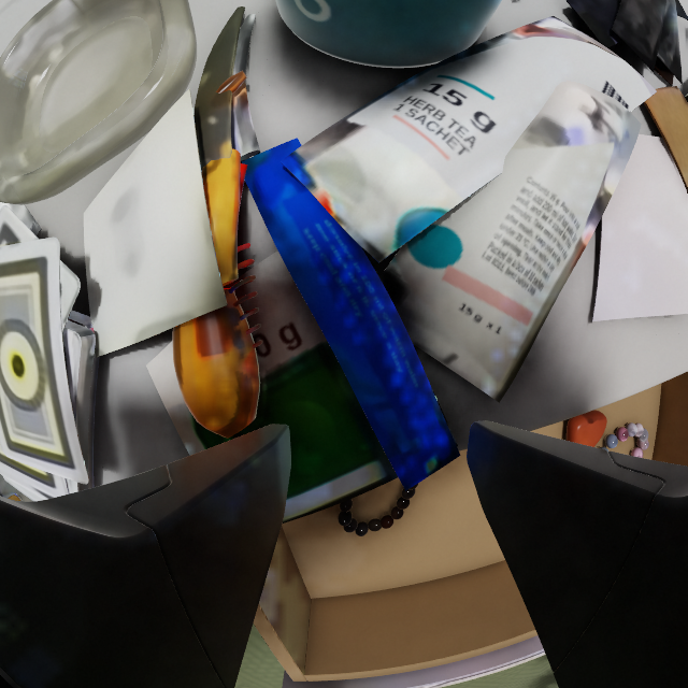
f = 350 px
Give me the depth of pixel 223,313. Roughly is fine.
=> 9 cm
Give me the depth of the blue stick sachet located at 412,400. Roughly is fine.
=> 9 cm
Give me the depth of the flat white sheet located at 128,294. Roughly is fine.
=> 9 cm
